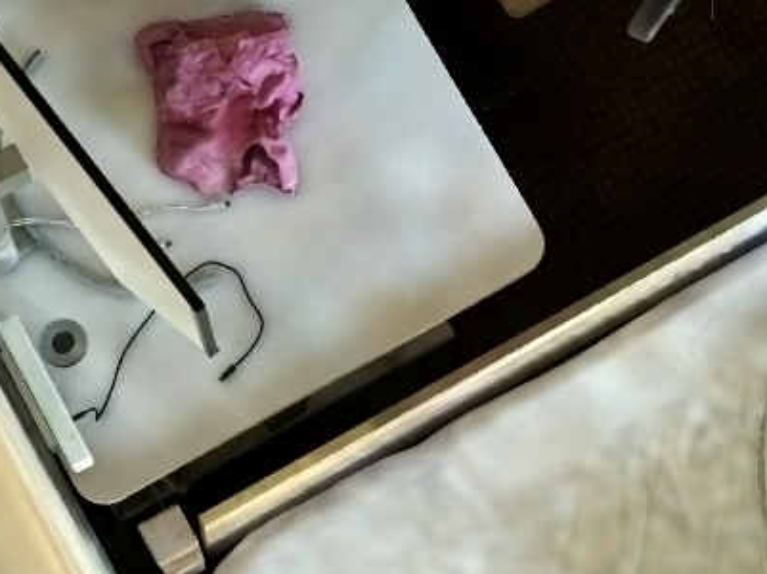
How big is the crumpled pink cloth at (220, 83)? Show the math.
Physical span ≈ 25.1 cm
Opposite edges: (214, 17), (232, 195)
Apparent span = √((232 - 214)² + (195 - 17)²) = 179 px
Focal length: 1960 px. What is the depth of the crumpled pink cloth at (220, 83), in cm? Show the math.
Distance = focal length × physical span / apparent span = 1960 × 25.1 / 179 = 274.8 cm
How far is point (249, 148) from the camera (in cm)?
267.7
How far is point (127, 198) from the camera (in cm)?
270.5
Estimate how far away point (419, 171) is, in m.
2.752
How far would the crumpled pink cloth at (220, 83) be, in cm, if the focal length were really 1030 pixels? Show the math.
Distance = focal length × physical span / apparent span = 1030 × 25.1 / 179 = 144.4 cm
